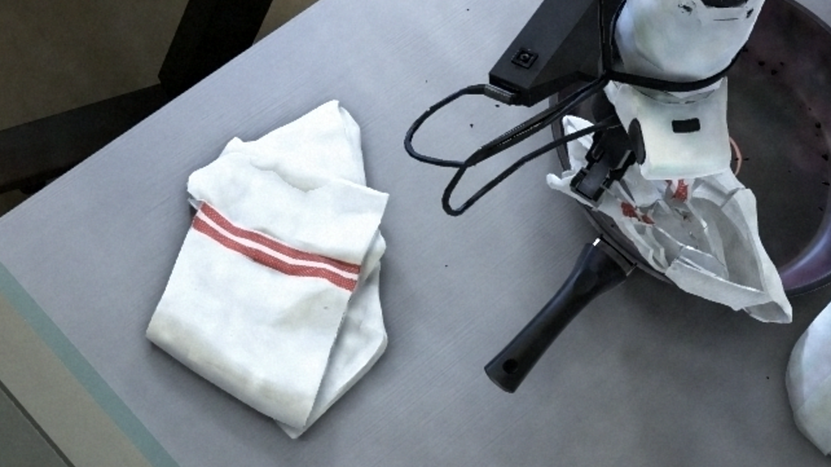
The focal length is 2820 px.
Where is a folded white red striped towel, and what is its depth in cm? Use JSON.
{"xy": [240, 314], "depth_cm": 220.4}
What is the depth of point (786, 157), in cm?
243.9
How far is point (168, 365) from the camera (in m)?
2.19
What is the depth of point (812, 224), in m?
2.42
